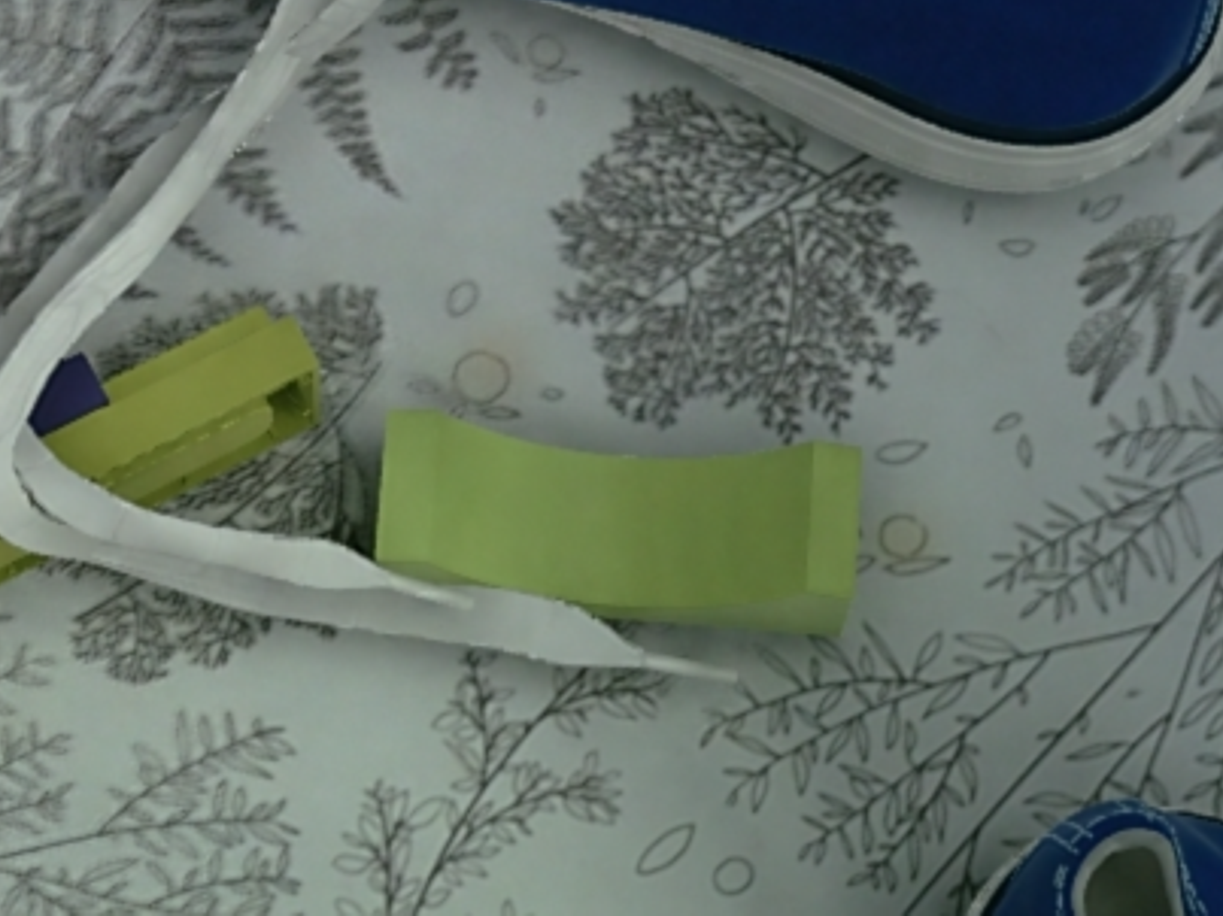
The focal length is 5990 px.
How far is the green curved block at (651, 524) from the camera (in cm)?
93.4
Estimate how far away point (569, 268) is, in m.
0.981
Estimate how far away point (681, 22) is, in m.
0.958
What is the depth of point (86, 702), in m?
0.960
